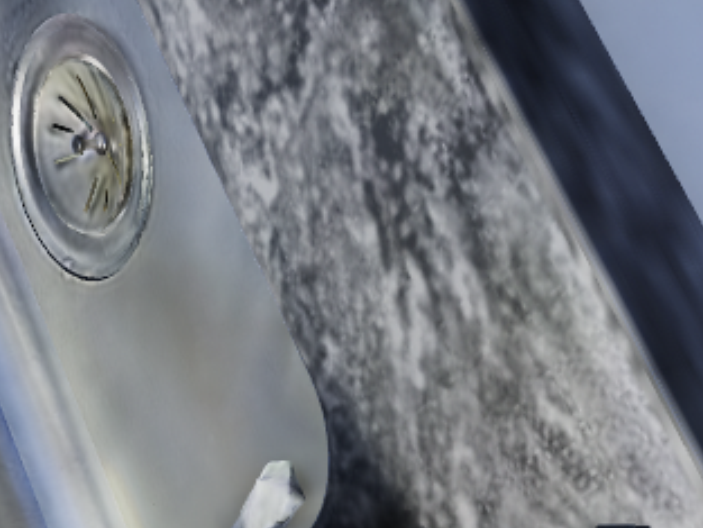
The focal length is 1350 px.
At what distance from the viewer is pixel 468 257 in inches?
10.61

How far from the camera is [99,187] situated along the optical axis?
0.685 meters

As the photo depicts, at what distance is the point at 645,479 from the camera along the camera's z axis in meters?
0.241

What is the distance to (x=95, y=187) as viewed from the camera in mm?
688

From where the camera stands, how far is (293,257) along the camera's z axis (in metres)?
0.313

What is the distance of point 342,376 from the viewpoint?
0.305 m
